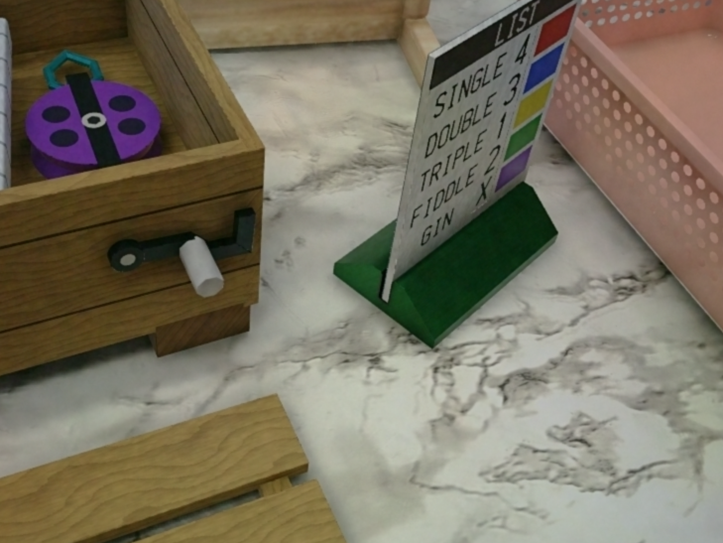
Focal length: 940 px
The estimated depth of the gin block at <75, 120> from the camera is 446 millimetres.
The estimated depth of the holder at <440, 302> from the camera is 465 millimetres.
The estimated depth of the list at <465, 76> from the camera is 393 millimetres.
